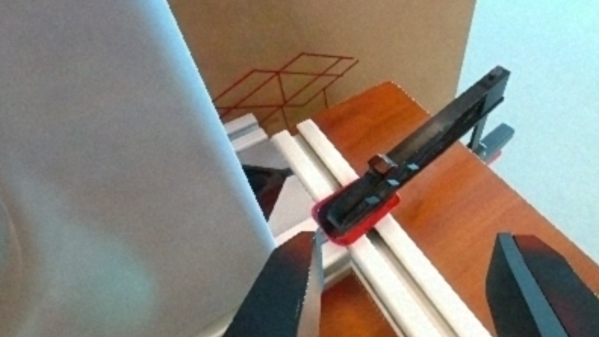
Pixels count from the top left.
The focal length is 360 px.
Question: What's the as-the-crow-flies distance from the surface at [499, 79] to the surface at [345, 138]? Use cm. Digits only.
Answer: 15.3

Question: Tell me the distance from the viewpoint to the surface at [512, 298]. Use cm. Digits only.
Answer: 8.1

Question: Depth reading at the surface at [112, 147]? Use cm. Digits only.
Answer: 12.0

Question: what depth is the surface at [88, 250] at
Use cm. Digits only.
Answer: 14.6

